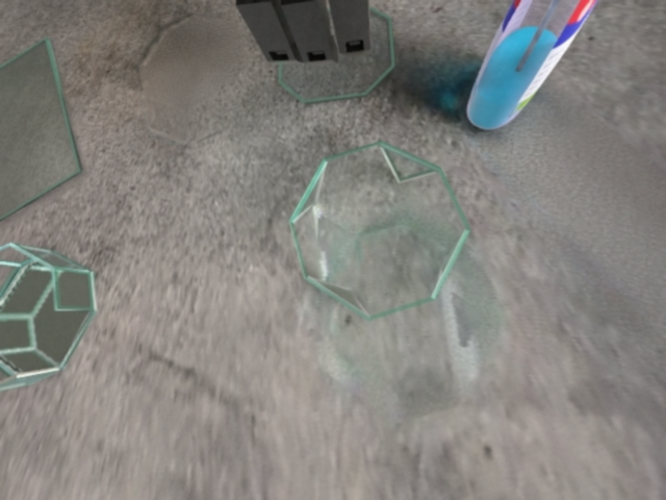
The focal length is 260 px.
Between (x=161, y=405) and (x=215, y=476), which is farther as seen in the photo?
(x=161, y=405)

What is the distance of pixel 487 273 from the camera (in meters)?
0.242

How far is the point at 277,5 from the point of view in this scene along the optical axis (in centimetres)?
21.9

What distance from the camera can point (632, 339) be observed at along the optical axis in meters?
0.212

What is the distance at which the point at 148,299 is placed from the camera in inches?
11.66

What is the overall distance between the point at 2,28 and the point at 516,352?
942 millimetres

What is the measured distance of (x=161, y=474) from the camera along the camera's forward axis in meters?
0.251

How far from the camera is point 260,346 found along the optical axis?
0.861 ft

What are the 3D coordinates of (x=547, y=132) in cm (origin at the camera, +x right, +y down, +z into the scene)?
(21.8, -11.9, 26.2)

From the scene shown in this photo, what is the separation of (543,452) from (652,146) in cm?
29.2

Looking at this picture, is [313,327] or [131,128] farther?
[131,128]

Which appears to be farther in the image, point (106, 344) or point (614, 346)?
point (106, 344)

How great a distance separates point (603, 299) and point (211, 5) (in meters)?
0.608

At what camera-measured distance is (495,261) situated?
0.243m

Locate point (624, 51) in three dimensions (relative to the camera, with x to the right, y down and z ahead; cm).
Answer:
(30.2, -20.5, 26.7)

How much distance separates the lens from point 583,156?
0.823 ft

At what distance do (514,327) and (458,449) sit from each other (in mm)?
113
